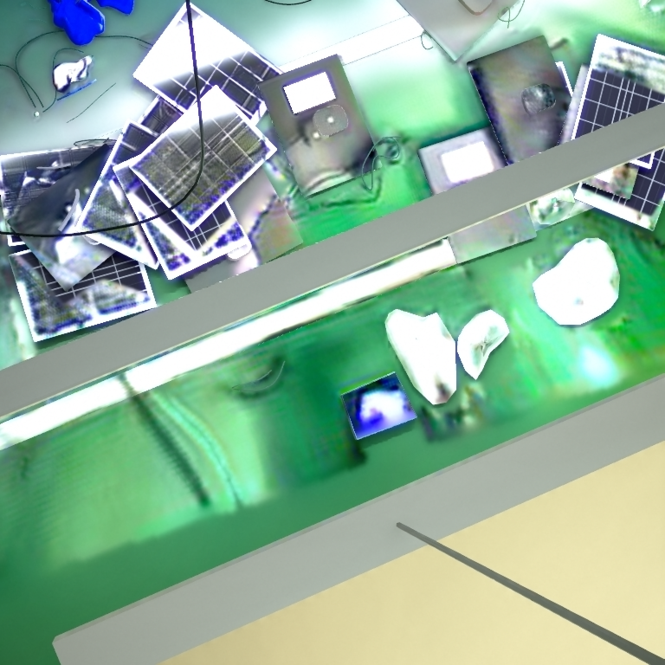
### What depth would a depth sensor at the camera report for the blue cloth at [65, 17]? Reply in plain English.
Roughly 2.44 m.

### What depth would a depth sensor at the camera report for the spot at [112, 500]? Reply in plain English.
Roughly 2.44 m.

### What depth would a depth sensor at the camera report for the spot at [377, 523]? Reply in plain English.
Roughly 1.34 m.

